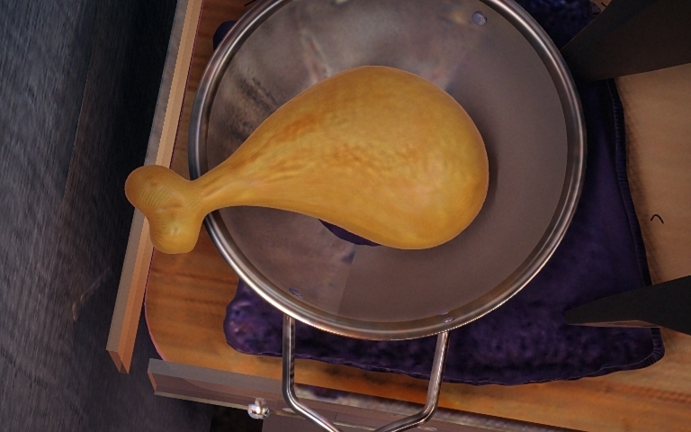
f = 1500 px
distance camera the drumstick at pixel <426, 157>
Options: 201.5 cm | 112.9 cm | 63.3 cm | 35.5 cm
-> 35.5 cm
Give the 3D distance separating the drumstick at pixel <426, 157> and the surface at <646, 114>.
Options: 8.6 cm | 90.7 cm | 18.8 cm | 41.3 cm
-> 8.6 cm
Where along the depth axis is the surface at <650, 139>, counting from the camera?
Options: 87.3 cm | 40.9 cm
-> 40.9 cm
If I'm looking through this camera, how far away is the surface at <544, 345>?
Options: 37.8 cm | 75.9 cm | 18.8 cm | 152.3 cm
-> 37.8 cm
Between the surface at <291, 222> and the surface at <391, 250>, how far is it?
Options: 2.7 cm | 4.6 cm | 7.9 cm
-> 2.7 cm
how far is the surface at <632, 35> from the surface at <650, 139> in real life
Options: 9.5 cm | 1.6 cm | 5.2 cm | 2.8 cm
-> 5.2 cm
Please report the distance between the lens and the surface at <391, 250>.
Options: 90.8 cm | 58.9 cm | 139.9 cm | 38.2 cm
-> 38.2 cm
